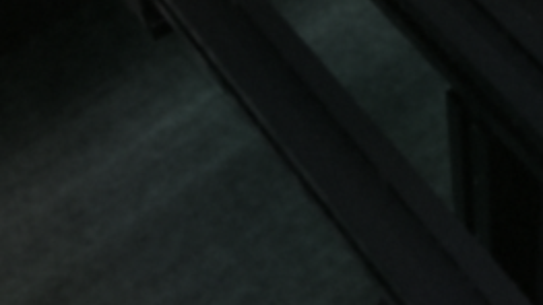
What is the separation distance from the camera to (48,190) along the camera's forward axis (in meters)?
1.341

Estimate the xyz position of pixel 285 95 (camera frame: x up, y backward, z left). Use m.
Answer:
(0.021, -0.434, -0.005)

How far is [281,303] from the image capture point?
3.992 ft

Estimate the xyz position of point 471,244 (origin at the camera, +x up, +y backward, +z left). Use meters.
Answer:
(-0.030, -0.383, -0.065)

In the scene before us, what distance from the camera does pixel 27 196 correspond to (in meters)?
1.340

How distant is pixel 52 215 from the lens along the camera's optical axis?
1321 millimetres

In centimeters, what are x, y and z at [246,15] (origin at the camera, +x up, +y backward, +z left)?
(5.2, -45.3, 0.9)

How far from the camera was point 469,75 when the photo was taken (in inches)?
16.93

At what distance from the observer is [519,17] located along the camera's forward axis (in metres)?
0.430

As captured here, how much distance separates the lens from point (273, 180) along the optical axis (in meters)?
1.304

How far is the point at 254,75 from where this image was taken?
43.5 cm

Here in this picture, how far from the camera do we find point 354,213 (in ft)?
1.300
